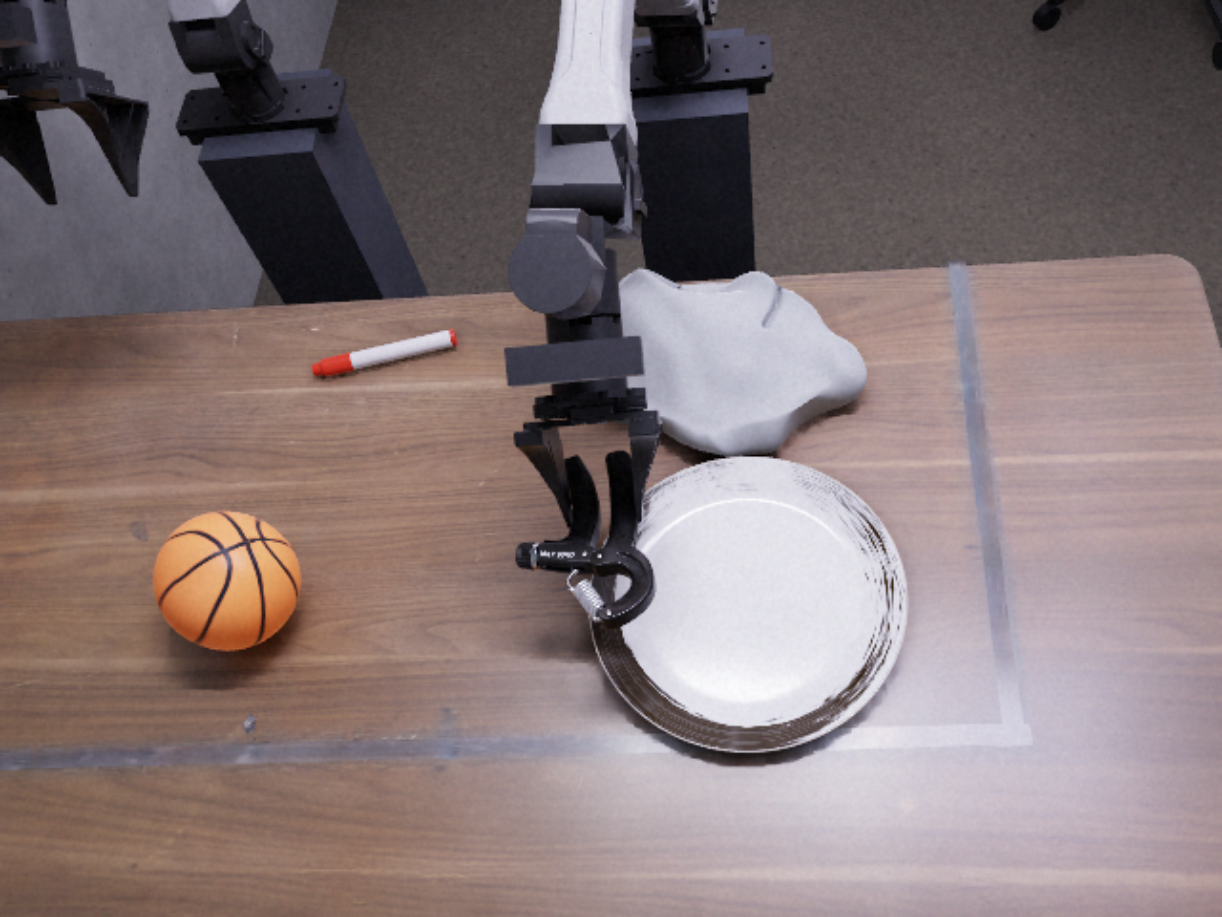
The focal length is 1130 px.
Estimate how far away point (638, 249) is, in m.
2.307
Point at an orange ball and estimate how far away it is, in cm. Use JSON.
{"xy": [212, 577], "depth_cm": 89.6}
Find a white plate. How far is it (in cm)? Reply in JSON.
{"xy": [734, 604], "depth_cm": 93.6}
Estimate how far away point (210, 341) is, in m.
1.171
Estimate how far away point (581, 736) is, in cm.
90.0
